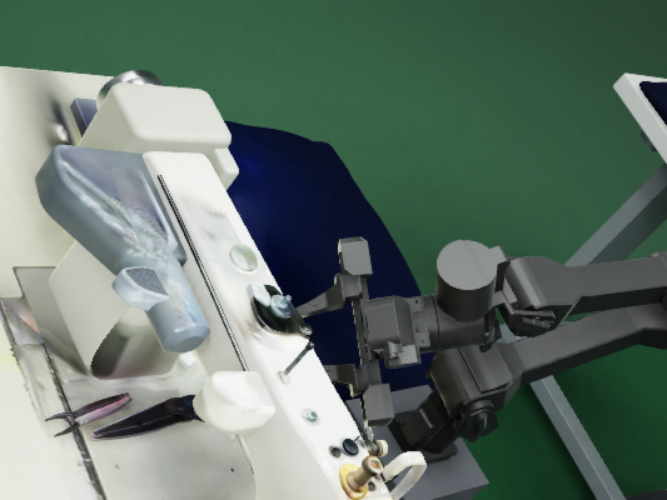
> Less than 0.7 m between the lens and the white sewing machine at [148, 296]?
No
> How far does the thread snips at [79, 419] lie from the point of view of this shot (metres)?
1.38
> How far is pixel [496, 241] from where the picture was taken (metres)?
3.36
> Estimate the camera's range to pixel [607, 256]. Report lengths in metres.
2.91
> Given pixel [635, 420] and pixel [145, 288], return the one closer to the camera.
pixel [145, 288]
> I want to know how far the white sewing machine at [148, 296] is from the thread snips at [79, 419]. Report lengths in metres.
0.17
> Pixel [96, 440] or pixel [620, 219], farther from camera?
pixel [620, 219]
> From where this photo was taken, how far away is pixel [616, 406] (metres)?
3.18
